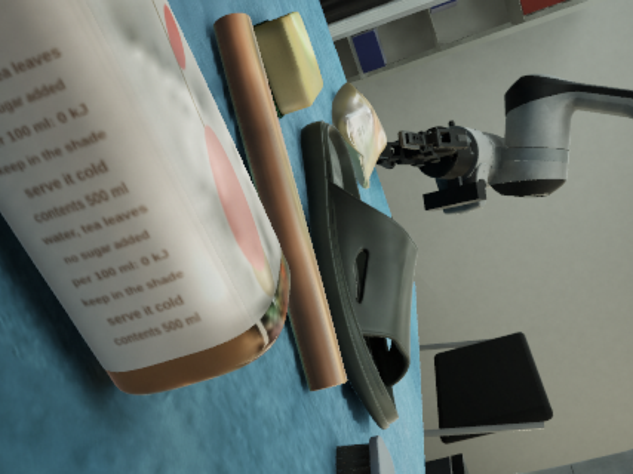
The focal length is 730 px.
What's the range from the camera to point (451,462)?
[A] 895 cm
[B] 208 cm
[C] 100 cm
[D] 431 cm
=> [C] 100 cm
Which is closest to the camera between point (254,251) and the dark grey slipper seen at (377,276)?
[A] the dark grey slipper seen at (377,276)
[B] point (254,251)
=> [B] point (254,251)
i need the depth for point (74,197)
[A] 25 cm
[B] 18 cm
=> [B] 18 cm
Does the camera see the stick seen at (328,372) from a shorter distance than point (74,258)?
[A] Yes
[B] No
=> [B] No
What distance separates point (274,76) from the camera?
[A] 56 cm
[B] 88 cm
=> [A] 56 cm
